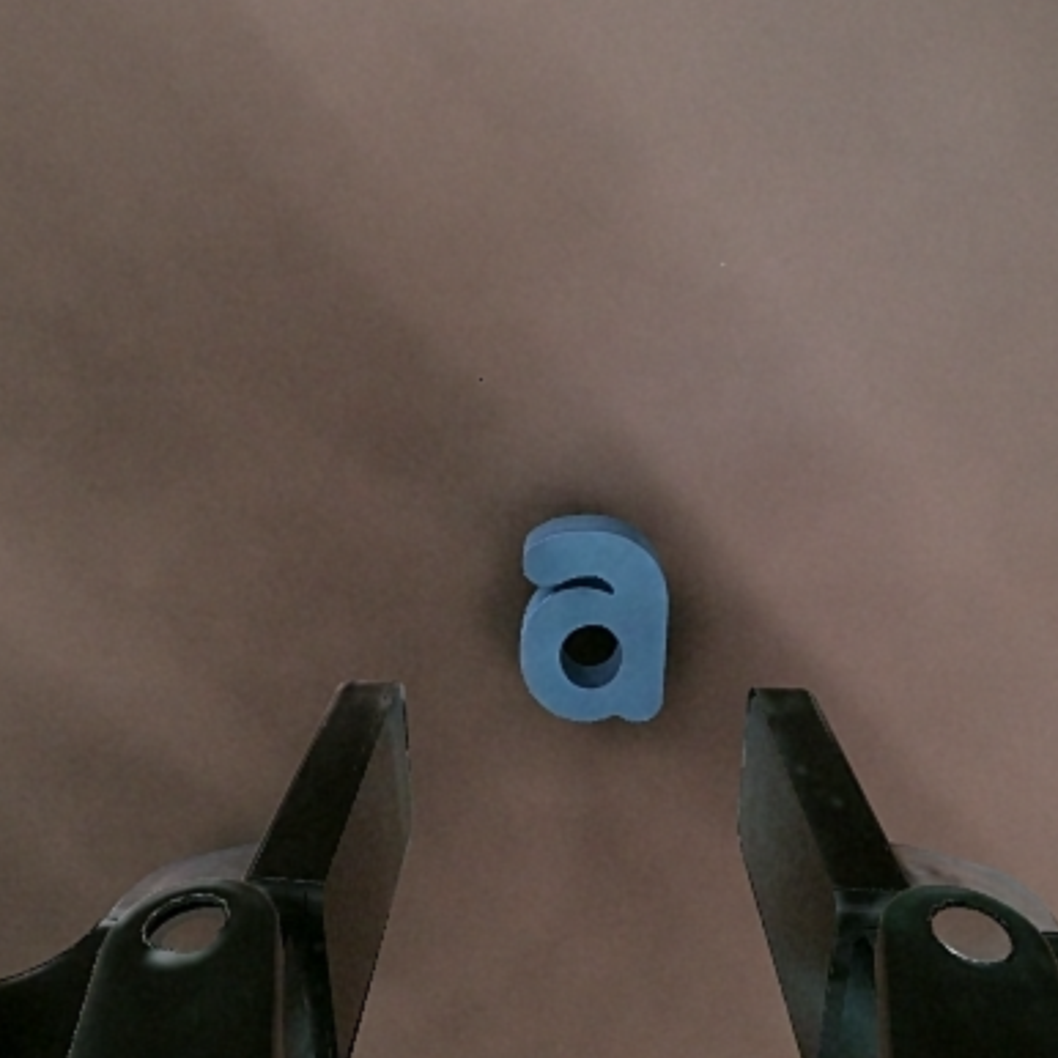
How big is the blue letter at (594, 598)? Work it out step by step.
Physical size ≈ 3.4 cm
Endpoints: (594, 515), (594, 720)
Size in pixels = 720 − 515 = 205 px
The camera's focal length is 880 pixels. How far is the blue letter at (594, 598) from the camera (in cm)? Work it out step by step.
Distance from the camera = focal length × physical size ÷ size in pixels = 880 × 3.4 ÷ 205 = 14.6 cm
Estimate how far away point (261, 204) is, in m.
0.122
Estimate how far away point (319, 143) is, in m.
0.119
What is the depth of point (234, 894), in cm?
6.4
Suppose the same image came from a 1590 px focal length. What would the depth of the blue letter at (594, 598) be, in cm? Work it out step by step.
Distance from the camera = focal length × physical size ÷ size in pixels = 1590 × 3.4 ÷ 205 = 26.4 cm
